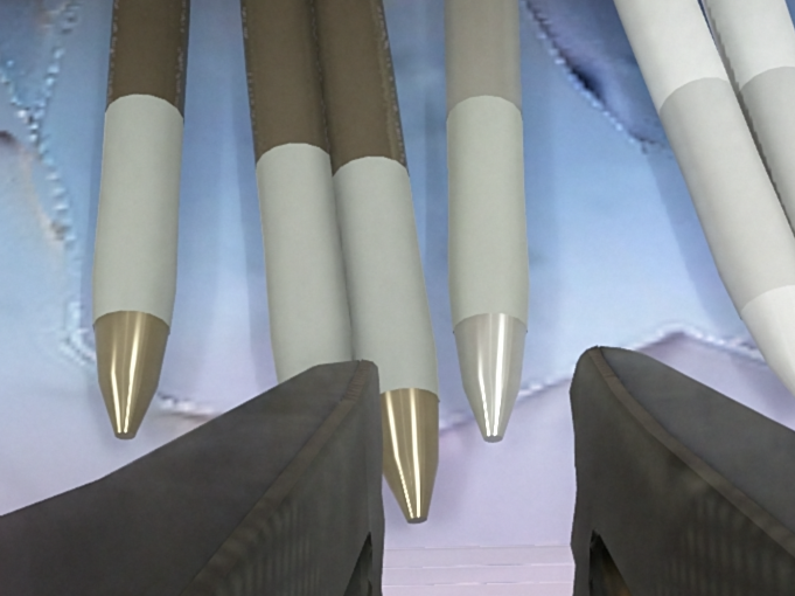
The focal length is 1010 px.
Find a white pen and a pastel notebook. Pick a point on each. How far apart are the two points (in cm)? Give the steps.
White pen: at (775, 299), depth ≈ 12.8 cm
Pastel notebook: at (557, 570), depth ≈ 13.1 cm
Gap across the image ≈ 4.4 cm
Depth gap = 13.1 - 12.8 = 0.3 cm
Total distance = √(gap across the image² + depth gap²) = √(4.4² + 0.3²) = 4.4 cm
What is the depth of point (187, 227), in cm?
14.3
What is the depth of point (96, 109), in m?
0.153
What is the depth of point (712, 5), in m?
0.156
